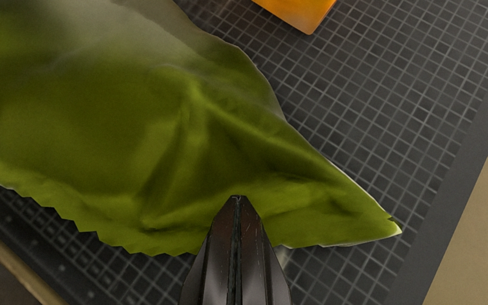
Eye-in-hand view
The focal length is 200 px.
* **end effector to point (19, 120) axial:** 39mm
* **forward distance from the fingertips along the gripper's pointing direction to point (139, 7):** 121mm
* **fingertips to point (168, 53) along approach axis:** 84mm
